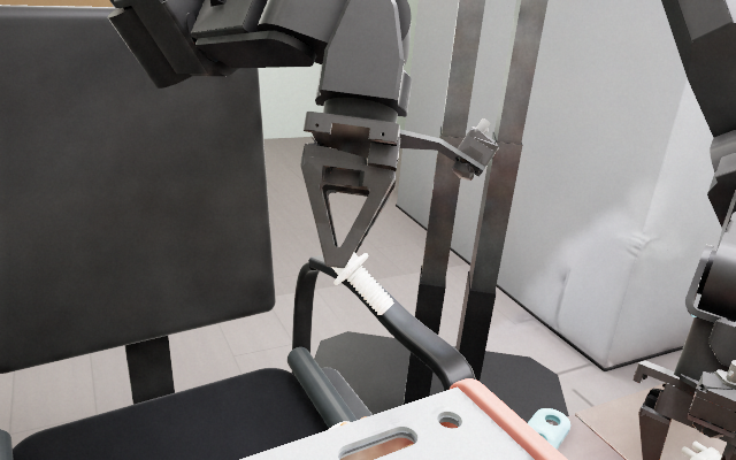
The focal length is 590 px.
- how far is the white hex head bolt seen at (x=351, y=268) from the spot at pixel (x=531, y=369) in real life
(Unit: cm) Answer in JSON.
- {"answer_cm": 118.8}
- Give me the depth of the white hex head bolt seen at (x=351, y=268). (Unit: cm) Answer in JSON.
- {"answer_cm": 42.4}
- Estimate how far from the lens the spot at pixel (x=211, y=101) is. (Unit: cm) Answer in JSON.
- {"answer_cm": 92.8}
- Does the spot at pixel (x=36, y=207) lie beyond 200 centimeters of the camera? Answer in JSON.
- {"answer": false}
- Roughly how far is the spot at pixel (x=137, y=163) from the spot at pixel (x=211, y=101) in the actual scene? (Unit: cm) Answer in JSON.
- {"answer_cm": 14.8}
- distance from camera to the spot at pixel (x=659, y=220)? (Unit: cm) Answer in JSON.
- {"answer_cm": 173.8}
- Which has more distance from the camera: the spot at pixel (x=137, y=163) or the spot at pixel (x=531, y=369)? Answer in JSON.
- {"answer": "spot at pixel (x=531, y=369)"}
